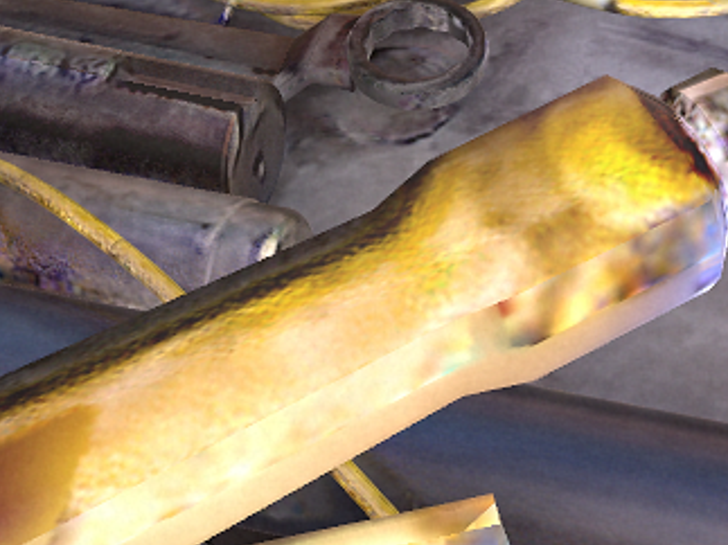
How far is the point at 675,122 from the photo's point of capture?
161mm

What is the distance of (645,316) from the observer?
0.534 ft

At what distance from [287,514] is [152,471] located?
252 mm

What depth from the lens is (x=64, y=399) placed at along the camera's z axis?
153 millimetres

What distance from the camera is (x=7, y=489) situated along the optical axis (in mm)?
149

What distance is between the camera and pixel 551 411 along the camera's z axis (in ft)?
1.260

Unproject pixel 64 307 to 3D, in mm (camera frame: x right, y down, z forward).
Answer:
(-80, 9, 427)

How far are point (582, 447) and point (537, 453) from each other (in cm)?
1.1

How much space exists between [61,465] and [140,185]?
12.22 inches

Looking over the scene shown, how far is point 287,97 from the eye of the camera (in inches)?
20.34

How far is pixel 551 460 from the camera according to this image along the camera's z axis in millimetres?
375

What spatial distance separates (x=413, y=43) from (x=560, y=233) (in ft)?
1.257

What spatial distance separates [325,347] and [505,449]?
0.759 ft

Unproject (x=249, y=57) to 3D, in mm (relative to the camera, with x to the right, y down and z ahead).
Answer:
(-38, -71, 527)

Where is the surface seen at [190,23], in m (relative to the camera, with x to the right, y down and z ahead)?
(-0.059, -0.084, 0.539)

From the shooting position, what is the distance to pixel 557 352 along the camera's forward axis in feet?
0.524

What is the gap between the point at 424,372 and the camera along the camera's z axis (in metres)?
0.155
